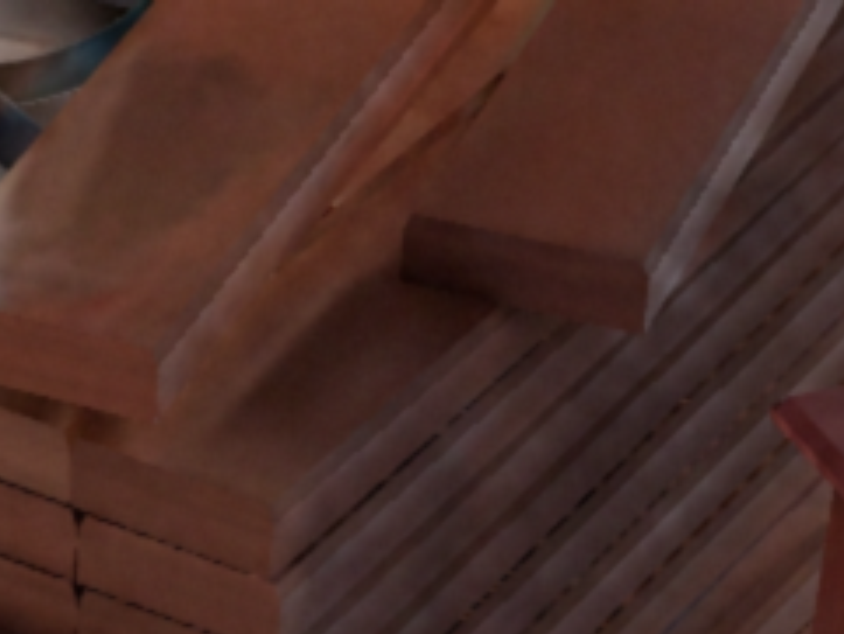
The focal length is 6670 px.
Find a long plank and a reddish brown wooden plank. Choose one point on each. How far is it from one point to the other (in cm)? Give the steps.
Long plank: at (576, 236), depth ≈ 151.3 cm
Reddish brown wooden plank: at (204, 218), depth ≈ 148.1 cm
Difference across the image ≈ 8.6 cm
Depth difference = 151.3 − 148.1 = 3.2 cm
Distance = √(difference across the image² + depth difference²) = √(8.6² + 3.2²) = 9.2 cm
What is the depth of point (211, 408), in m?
1.487
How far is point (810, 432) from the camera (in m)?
1.306
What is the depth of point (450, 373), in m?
1.510
